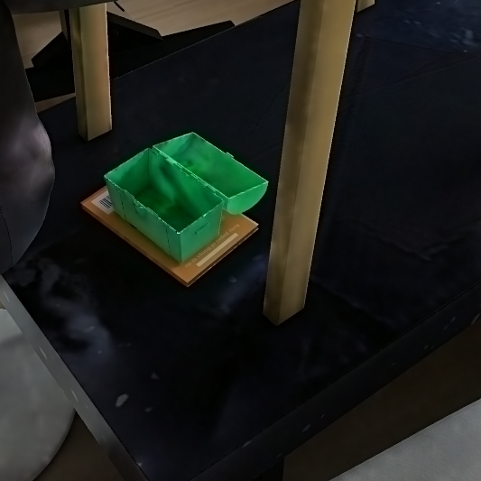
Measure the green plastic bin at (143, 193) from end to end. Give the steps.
Real size ≈ 15.6 cm
Edges: (135, 227), (224, 152)
Size in the image = √((224 − 135)² + (227 − 152)²) = 116 px
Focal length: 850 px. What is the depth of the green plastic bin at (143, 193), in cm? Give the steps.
Depth = focal length × real size / size in the image = 850 × 15.6 / 116 = 114.3 cm
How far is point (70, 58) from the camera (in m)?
1.866
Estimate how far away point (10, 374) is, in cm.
137.5
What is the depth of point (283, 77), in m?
1.311
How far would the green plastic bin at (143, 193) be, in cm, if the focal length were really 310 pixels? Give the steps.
Depth = focal length × real size / size in the image = 310 × 15.6 / 116 = 41.7 cm
